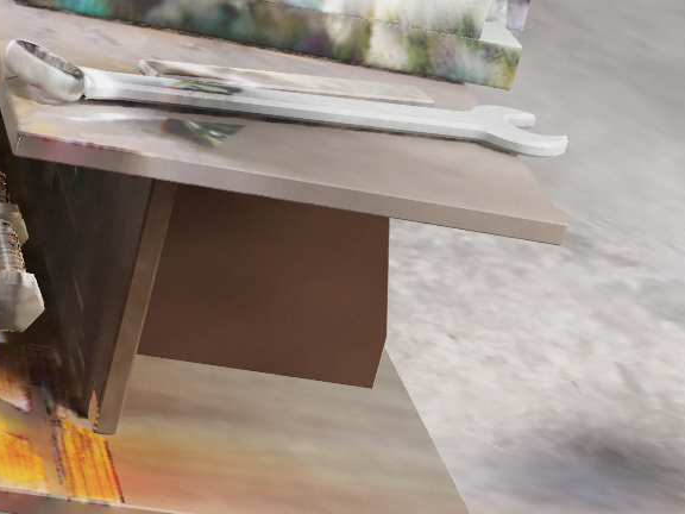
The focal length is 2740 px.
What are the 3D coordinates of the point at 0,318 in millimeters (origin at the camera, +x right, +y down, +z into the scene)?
(-148, 27, 1190)

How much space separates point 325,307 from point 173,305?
78 mm

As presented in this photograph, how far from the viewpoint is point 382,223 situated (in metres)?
1.374

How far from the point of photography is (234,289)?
1371 mm

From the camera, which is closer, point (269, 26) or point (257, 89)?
point (257, 89)

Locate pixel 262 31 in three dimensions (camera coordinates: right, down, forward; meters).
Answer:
(-0.039, -0.110, 1.338)

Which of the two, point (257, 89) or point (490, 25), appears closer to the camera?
point (257, 89)

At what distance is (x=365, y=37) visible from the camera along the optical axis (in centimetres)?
135.0

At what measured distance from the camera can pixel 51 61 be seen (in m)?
1.206

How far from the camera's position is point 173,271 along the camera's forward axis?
136.0 centimetres

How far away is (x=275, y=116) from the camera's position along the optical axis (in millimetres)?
1237

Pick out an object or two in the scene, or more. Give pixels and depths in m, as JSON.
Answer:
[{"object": "silver combination spanner", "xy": [504, 136], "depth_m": 1.281}, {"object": "threaded metal bolt", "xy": [16, 306], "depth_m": 1.189}]

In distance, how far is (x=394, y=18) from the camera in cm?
134.9

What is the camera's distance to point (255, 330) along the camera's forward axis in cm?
138.2

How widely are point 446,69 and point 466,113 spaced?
0.075m

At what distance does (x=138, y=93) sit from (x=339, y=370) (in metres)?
0.252

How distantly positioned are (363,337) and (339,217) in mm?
68

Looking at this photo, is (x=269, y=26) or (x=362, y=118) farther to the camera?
(x=269, y=26)
